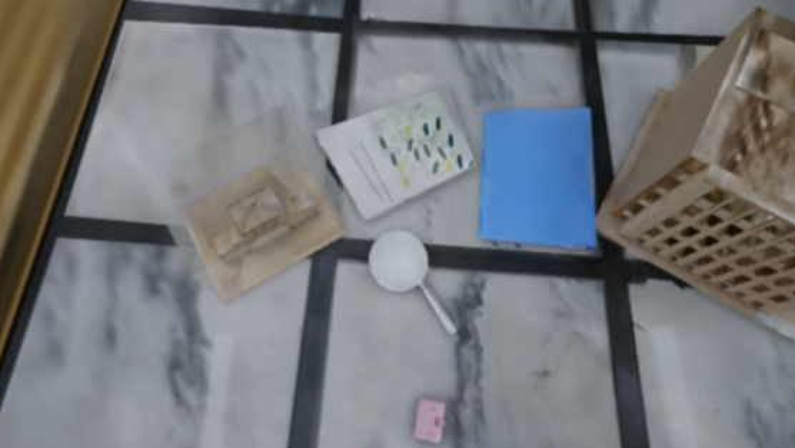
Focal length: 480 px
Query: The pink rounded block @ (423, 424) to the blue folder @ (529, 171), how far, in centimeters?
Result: A straight line from the pink rounded block @ (423, 424) to the blue folder @ (529, 171) would be 55.1 centimetres long.
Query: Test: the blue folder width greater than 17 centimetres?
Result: Yes.
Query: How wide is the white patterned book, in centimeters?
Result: Side to side, the width of the white patterned book is about 29.0 centimetres.
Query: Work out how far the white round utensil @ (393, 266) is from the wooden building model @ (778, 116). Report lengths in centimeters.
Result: Measured in 3D, the distance from the white round utensil @ (393, 266) to the wooden building model @ (778, 116) is 67.9 centimetres.
